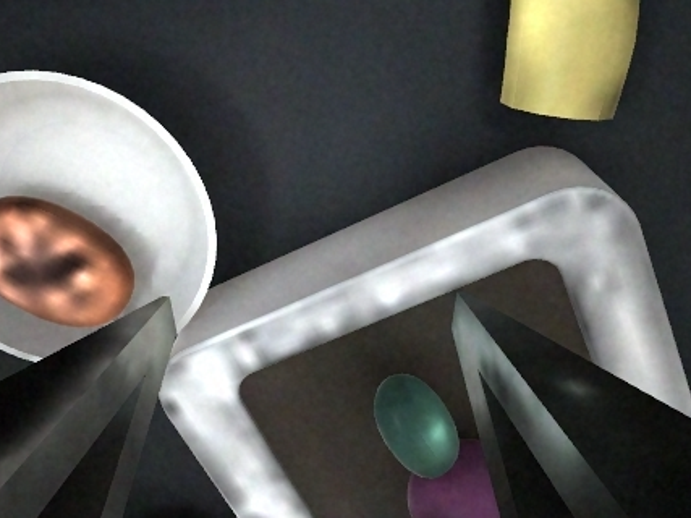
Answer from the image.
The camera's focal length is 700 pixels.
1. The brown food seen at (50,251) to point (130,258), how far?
approx. 3.0 centimetres
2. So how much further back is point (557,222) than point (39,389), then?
approx. 9.9 centimetres
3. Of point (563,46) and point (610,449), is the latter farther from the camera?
no
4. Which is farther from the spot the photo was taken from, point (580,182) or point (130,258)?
point (130,258)
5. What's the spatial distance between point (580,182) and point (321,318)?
approx. 8.5 centimetres
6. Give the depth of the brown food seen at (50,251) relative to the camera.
approx. 22.5 centimetres
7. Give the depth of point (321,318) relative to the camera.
approx. 21.2 centimetres
